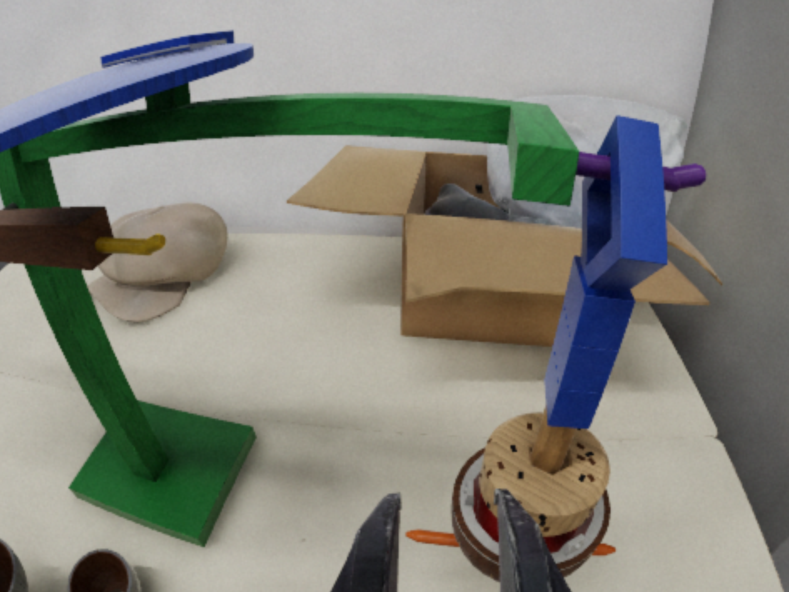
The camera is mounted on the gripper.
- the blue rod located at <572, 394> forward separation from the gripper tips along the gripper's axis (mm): 24
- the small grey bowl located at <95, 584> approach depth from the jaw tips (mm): 21
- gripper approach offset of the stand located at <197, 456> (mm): 159
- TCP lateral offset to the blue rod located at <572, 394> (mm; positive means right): 37
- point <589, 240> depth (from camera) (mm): 119
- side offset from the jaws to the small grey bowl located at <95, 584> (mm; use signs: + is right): -258
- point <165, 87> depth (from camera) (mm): 82
